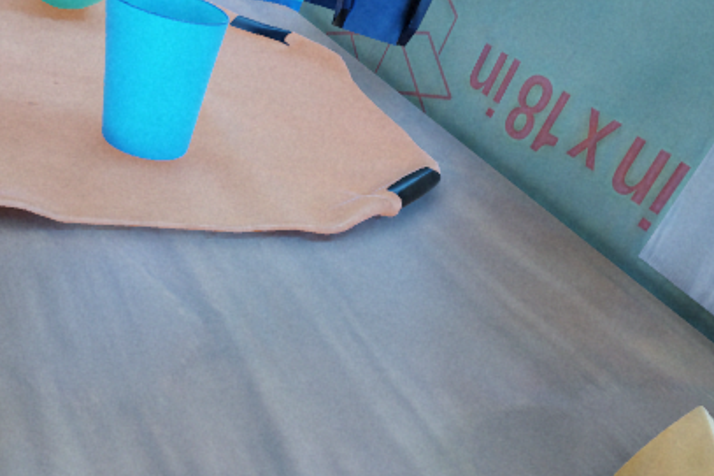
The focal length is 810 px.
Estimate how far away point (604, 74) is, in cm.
36.4
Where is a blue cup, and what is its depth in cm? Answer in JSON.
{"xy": [137, 85], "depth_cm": 27.7}
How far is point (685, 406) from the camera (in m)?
0.257
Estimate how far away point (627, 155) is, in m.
0.350
